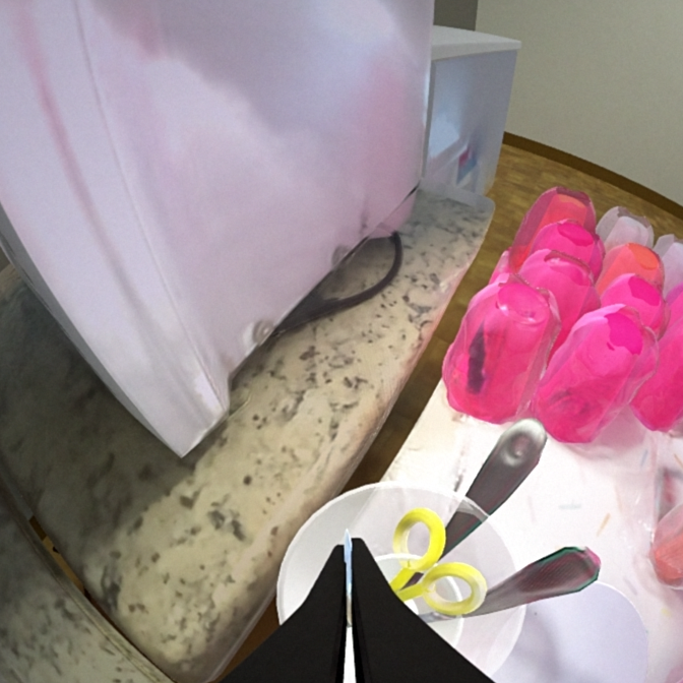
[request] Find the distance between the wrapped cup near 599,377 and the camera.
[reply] Its depth is about 253 mm.
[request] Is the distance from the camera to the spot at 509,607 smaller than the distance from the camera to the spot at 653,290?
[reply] Yep
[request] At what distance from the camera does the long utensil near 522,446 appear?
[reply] It's about 144 mm away.
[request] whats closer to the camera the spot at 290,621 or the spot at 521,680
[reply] The spot at 290,621 is closer.
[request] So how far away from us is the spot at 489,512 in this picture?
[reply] About 156 mm from the camera.
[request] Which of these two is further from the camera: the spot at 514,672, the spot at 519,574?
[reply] Farther: the spot at 514,672
